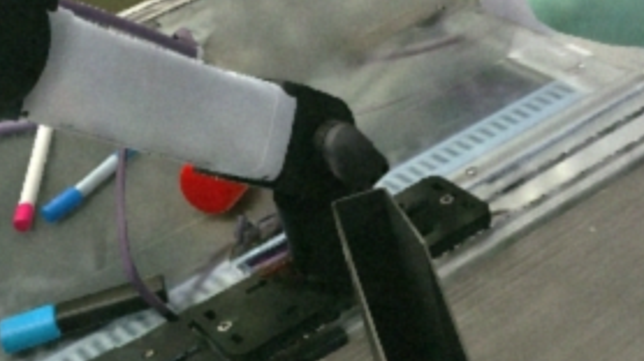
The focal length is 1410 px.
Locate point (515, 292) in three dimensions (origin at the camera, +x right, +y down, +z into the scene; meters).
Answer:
(0.120, 0.070, 0.872)

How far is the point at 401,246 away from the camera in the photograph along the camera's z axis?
407 mm

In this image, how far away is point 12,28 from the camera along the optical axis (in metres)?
0.62

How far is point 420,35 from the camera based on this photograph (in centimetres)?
119.7

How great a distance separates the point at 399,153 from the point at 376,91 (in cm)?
10.6

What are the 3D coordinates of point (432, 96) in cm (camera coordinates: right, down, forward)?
(8.6, -6.6, 110.2)

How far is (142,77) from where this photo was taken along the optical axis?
71.7 cm

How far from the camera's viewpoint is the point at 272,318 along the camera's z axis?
881mm

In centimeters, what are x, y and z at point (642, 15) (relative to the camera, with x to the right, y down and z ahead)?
(11.9, -6.1, 51.2)

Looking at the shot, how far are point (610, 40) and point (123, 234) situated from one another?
453 mm

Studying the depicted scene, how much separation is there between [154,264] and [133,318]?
0.06 m

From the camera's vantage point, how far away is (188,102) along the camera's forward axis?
2.448ft

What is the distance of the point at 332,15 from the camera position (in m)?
1.27

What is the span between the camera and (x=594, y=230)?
2.976 feet

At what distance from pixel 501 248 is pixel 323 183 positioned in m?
0.15

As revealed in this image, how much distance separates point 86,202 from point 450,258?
30.7 centimetres

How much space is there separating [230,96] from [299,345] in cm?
19.4

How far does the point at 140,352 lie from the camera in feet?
2.96
